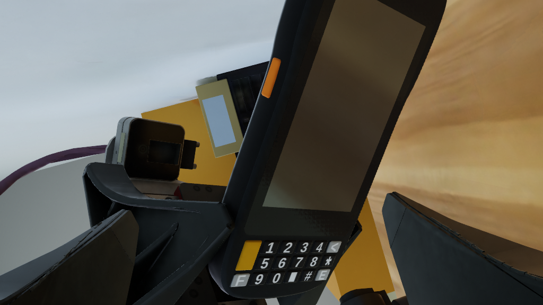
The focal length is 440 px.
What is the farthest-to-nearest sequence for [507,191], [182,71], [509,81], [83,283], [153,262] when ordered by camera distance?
[182,71] > [507,191] > [509,81] > [153,262] > [83,283]

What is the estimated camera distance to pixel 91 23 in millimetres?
737

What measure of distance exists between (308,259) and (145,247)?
0.263 feet

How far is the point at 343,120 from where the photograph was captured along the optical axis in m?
0.178

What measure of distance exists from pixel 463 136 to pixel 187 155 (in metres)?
0.255

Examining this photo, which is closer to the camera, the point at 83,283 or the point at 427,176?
the point at 83,283

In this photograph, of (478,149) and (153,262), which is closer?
(153,262)

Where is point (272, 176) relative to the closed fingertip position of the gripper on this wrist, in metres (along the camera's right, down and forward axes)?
(0.005, -0.006, 0.024)

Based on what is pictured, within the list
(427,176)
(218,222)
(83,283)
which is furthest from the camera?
(427,176)

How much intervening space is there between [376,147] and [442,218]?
8.5 centimetres

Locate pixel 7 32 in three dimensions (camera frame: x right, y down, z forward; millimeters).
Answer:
(-411, -187, 677)

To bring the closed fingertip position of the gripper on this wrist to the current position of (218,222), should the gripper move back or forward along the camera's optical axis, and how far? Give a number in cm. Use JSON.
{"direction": "forward", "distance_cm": 2.5}

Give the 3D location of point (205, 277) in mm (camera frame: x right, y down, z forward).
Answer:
(-37, 70, 244)

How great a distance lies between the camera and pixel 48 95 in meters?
1.118

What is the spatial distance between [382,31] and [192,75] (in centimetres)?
125.6

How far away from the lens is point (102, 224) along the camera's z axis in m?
0.127

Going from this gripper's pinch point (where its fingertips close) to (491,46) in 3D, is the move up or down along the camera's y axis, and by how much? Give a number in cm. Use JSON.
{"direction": "up", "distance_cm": 9.6}

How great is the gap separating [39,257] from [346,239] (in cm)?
14.2

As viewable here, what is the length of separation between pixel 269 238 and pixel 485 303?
0.103m

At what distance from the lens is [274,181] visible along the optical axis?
17.0cm

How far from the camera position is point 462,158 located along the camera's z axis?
0.417 metres

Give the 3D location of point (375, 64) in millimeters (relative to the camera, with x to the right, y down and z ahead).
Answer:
(42, -36, 176)

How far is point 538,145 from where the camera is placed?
31.5cm

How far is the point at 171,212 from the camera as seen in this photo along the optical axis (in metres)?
0.198

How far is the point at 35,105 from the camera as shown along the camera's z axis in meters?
1.183

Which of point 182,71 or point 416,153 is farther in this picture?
point 182,71

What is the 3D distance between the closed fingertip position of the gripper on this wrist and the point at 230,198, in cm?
3.0
